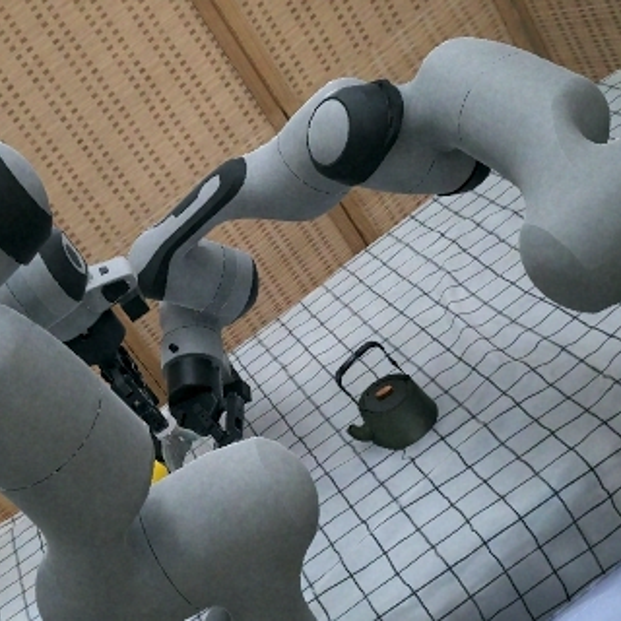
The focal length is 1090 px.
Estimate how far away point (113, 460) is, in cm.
76.7
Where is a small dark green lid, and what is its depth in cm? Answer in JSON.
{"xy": [385, 396], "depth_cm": 139.9}
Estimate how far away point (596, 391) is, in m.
1.265
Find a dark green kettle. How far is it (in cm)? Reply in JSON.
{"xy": [412, 427], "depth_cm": 137.8}
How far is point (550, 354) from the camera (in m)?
1.365
